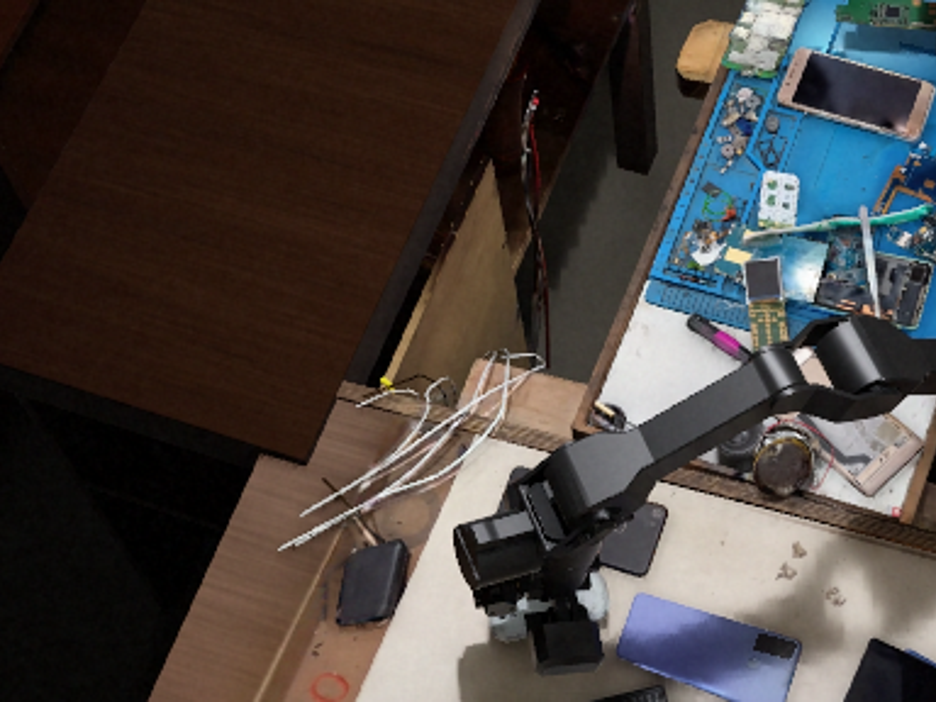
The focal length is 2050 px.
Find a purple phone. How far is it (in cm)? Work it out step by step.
Pixel: (652, 634)
Opposite edges: (624, 624), (791, 679)
Span in pixels = √((791 - 624)² + (679 - 624)²) = 176 px
Physical span ≈ 16.4 cm
Depth = focal length · physical span / span in pixels = 2050 · 16.4 / 176 = 191.0 cm
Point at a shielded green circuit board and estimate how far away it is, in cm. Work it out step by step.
Pixel: (766, 28)
Opposite edges: (736, 23), (789, 44)
Span in pixels = √((789 - 736)² + (44 - 23)²) = 57 px
Physical span ≈ 6.3 cm
Depth = focal length · physical span / span in pixels = 2050 · 6.3 / 57 = 226.6 cm
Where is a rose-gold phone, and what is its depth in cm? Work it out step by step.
Pixel: (895, 106)
Opposite edges: (787, 75), (925, 111)
Span in pixels = √((925 - 787)² + (111 - 75)²) = 143 px
Physical span ≈ 15.1 cm
Depth = focal length · physical span / span in pixels = 2050 · 15.1 / 143 = 216.5 cm
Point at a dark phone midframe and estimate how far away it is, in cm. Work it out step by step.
Pixel: (895, 301)
Opposite edges: (877, 287), (925, 297)
Span in pixels = √((925 - 877)² + (297 - 287)²) = 49 px
Physical span ≈ 4.8 cm
Depth = focal length · physical span / span in pixels = 2050 · 4.8 / 49 = 200.8 cm
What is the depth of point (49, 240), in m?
2.221
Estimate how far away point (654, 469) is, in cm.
169.8
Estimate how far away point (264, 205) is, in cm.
221.2
